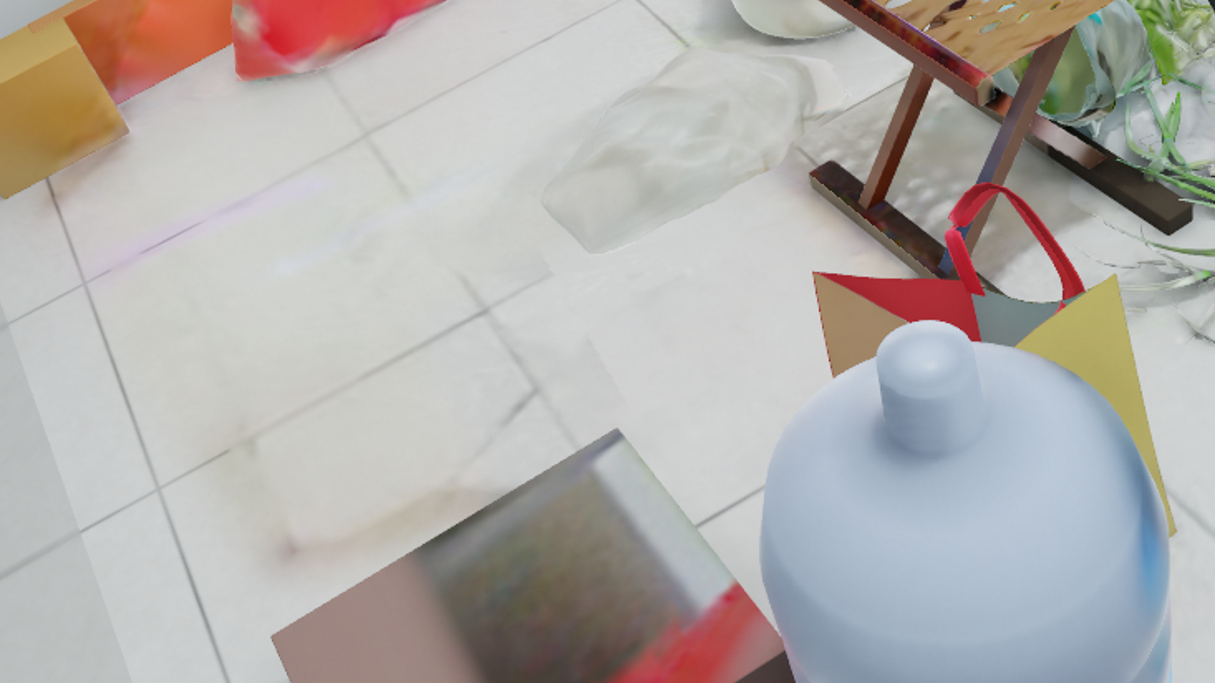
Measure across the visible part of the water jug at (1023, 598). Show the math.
True span ≈ 25.0 cm
Opposite edges: (793, 676), (1170, 550)
Span in the image = √((1170 − 793)² + (676 − 550)²) = 397 px
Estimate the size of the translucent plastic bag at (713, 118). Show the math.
True span ≈ 36.7 cm
Opposite edges: (547, 213), (817, 59)
Span in the image = √((817 − 547)² + (213 − 59)²) = 311 px
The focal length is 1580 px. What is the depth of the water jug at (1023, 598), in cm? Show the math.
Distance from the camera = focal length × true span ÷ span in the image = 1580 × 25.0 ÷ 397 = 99.5 cm
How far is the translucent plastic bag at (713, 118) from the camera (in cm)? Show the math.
Distance from the camera = focal length × true span ÷ span in the image = 1580 × 36.7 ÷ 311 = 186.5 cm
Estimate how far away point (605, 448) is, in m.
1.474
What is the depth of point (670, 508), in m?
1.406
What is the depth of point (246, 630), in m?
1.556
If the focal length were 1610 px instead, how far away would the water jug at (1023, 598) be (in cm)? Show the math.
Distance from the camera = focal length × true span ÷ span in the image = 1610 × 25.0 ÷ 397 = 101.4 cm
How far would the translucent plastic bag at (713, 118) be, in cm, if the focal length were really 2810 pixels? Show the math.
Distance from the camera = focal length × true span ÷ span in the image = 2810 × 36.7 ÷ 311 = 331.6 cm
